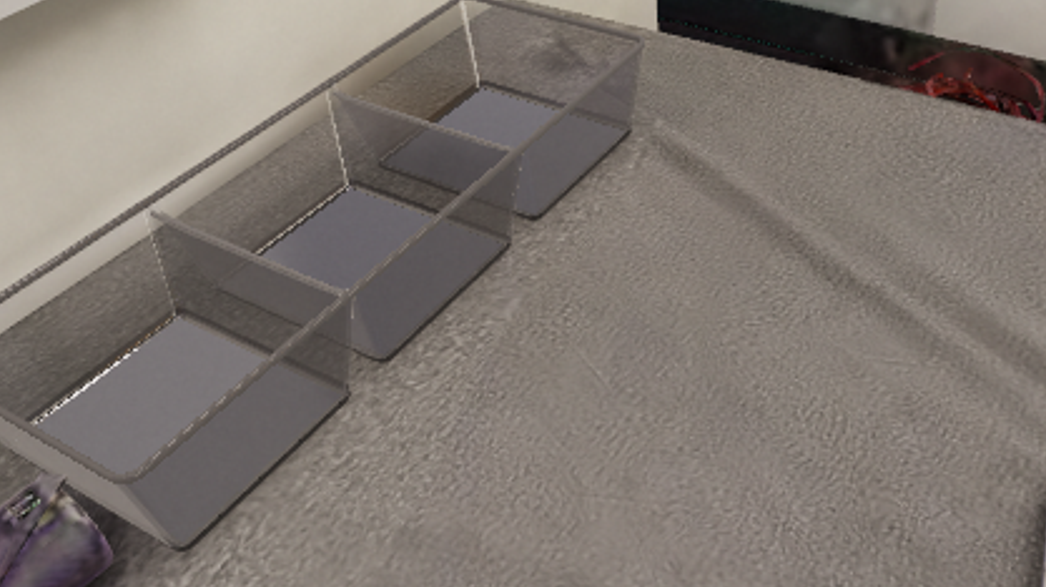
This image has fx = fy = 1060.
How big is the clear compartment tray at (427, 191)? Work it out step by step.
Actual span ≈ 31.9 cm
Opposite edges: (30, 462), (641, 65)
Span in the image = sqrt((641 - 30)^2 + (462 - 65)^2) = 729 px
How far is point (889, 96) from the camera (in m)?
0.605
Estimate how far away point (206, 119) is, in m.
0.542
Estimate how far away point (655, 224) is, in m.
0.523
